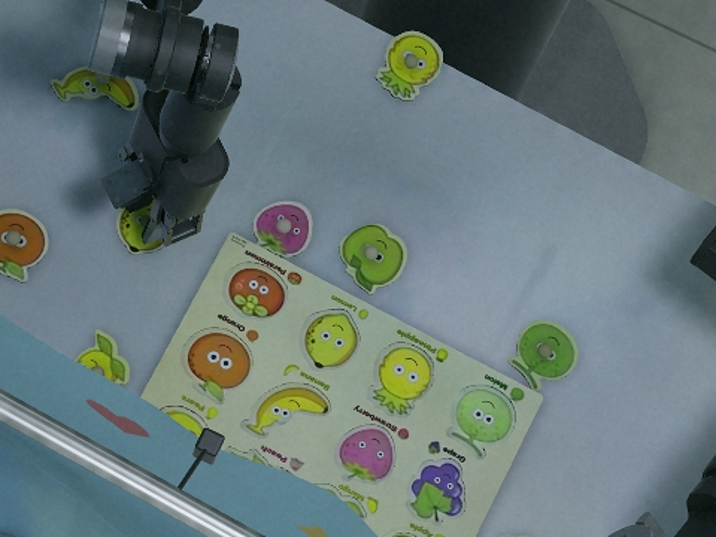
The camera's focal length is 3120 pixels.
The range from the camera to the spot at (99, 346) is 2.6 meters.
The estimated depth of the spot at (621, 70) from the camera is 3.5 meters.
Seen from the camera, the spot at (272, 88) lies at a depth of 2.7 meters.
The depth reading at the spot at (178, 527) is 2.1 meters.
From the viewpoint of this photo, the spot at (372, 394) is 2.6 meters away.
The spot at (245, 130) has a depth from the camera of 2.6 meters.
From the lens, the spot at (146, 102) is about 2.4 meters away.
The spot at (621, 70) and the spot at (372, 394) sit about 1.0 meters from each other.
